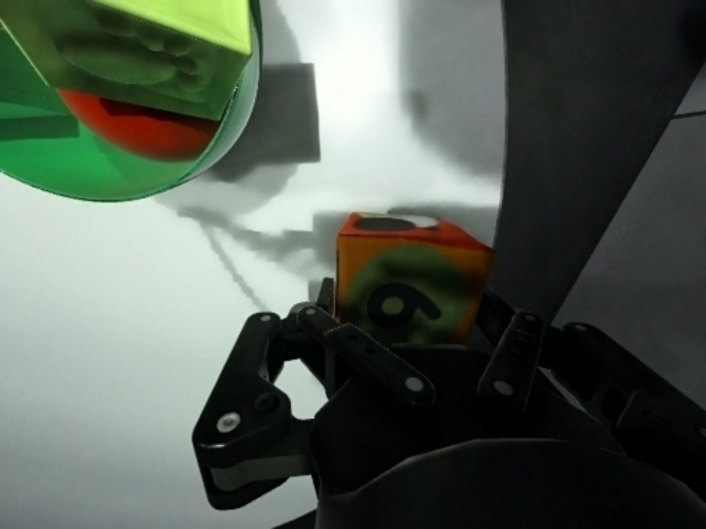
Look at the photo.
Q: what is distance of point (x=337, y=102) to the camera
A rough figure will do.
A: 17 cm.
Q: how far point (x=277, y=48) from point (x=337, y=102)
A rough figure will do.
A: 5 cm.
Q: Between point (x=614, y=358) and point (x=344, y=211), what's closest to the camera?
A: Point (x=614, y=358).
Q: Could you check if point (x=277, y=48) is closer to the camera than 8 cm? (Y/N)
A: N.
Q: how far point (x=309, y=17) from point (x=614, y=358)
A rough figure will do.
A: 23 cm.
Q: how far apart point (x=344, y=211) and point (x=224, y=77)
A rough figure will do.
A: 12 cm.
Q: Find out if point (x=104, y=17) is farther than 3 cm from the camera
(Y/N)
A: Y.
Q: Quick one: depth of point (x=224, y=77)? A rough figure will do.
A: 9 cm.
